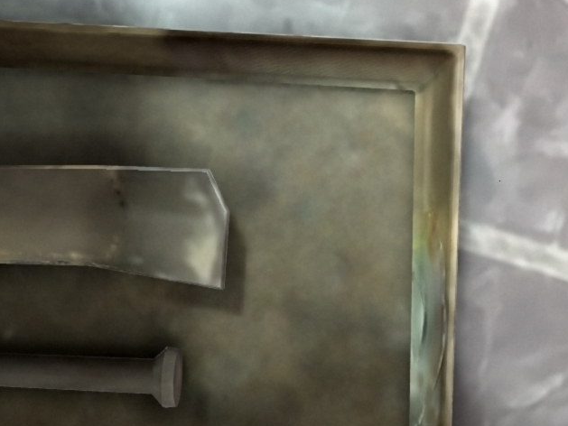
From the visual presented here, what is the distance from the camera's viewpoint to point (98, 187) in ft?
0.63

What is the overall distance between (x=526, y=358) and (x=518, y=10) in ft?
0.32

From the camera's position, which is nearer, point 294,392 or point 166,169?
point 166,169

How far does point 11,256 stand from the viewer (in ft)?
0.63

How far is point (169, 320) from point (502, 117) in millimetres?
109

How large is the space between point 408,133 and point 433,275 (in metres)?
0.04

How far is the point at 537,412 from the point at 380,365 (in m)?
0.05

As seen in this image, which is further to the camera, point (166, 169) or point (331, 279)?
point (331, 279)

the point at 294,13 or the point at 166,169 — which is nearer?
the point at 166,169

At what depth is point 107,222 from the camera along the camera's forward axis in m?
0.19

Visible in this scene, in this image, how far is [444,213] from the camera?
0.20 metres

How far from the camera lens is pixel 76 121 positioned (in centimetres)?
21.8

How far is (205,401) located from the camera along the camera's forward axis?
21.7 centimetres

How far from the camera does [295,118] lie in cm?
21.9

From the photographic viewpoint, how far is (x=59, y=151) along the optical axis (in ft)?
0.71

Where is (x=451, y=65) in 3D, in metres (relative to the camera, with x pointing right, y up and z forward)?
(0.042, 0.037, 0.201)

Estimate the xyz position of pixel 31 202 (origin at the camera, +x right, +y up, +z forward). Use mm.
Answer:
(-62, 3, 192)
